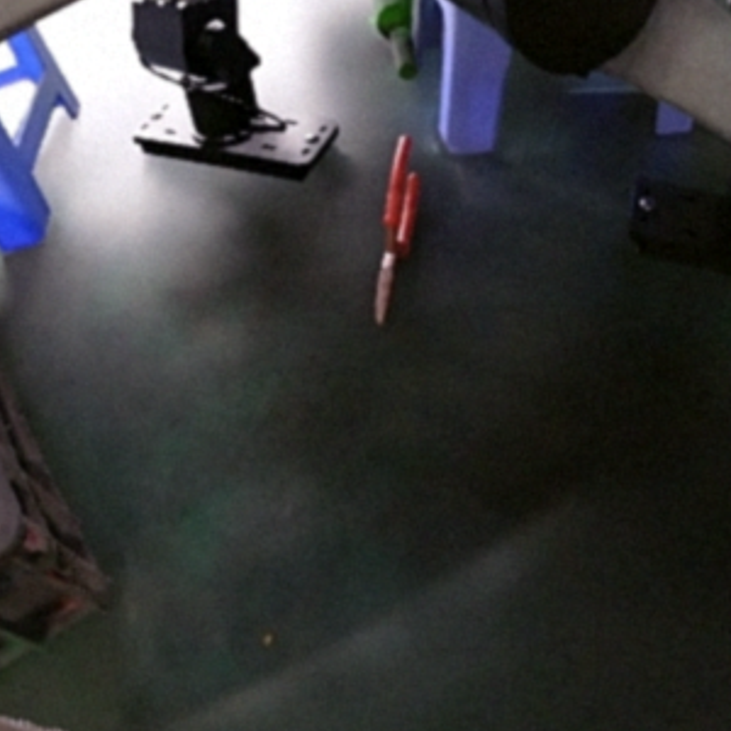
(1) Need depth of the spot at pixel (x=183, y=64) from the camera. In meters, please.
Solution: 0.428 metres.
(2) how much further is the spot at pixel (x=232, y=120) than the spot at pixel (x=622, y=67) from the cam
In meters, please.
Solution: 0.305 metres.
(3) The spot at pixel (x=310, y=127) — depth in meters?
Solution: 0.528 metres.
